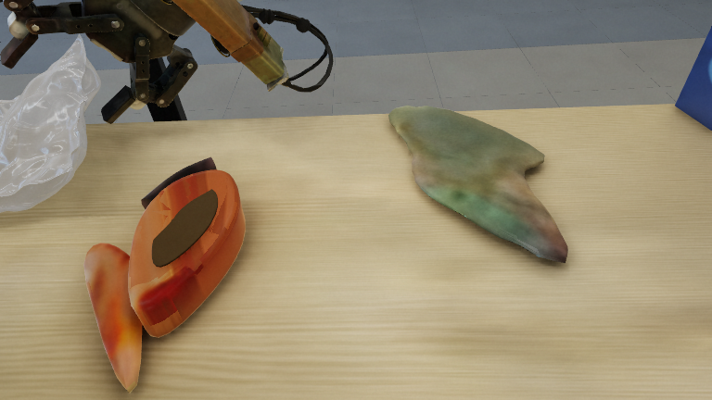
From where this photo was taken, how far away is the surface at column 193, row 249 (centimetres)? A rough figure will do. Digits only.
30

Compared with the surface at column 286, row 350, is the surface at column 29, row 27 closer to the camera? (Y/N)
N.

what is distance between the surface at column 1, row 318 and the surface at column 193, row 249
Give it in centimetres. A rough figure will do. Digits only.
14

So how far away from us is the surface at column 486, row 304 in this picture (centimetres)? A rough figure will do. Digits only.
30

